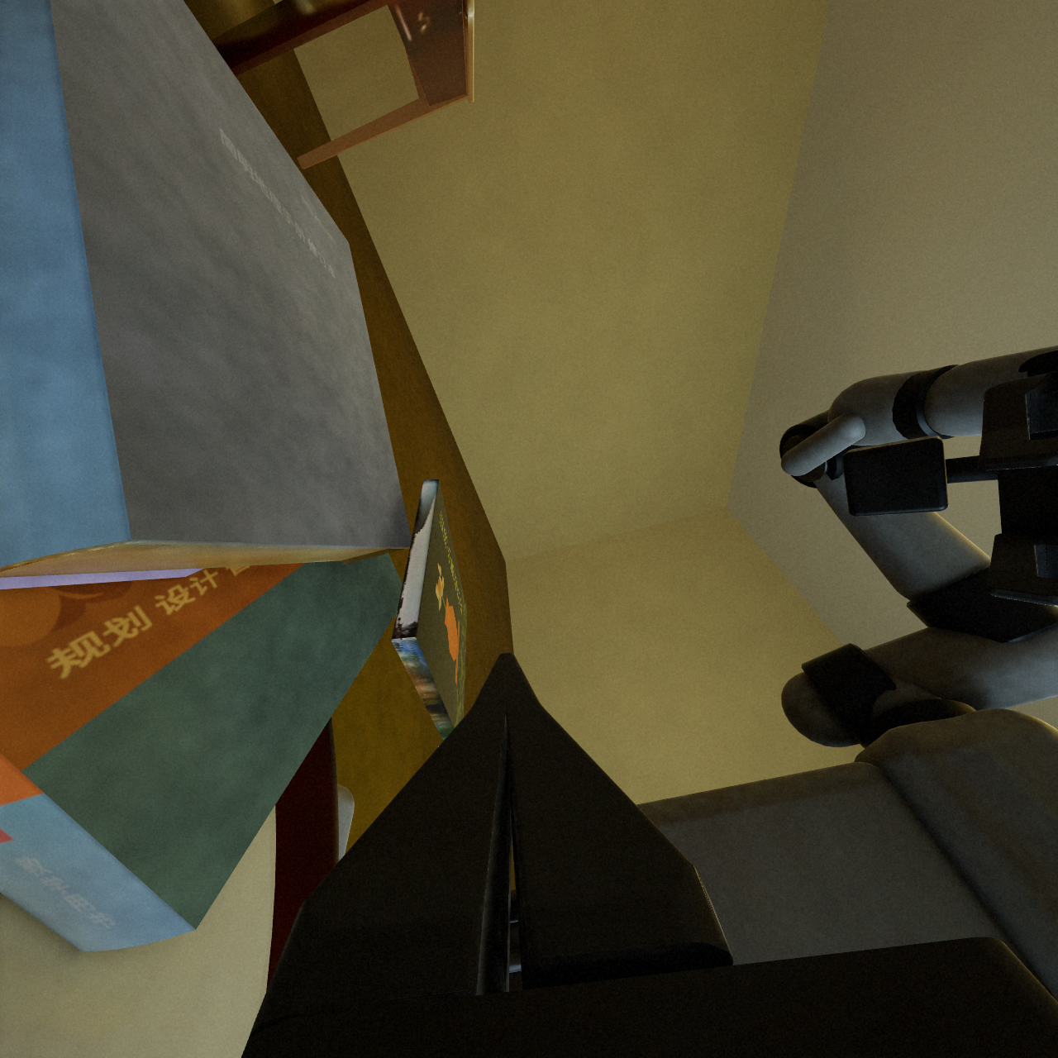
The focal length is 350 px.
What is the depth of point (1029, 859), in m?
0.236
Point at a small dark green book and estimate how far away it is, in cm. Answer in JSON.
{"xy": [431, 627], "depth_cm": 15.3}
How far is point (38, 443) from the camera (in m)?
0.065
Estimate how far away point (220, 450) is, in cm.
8.9
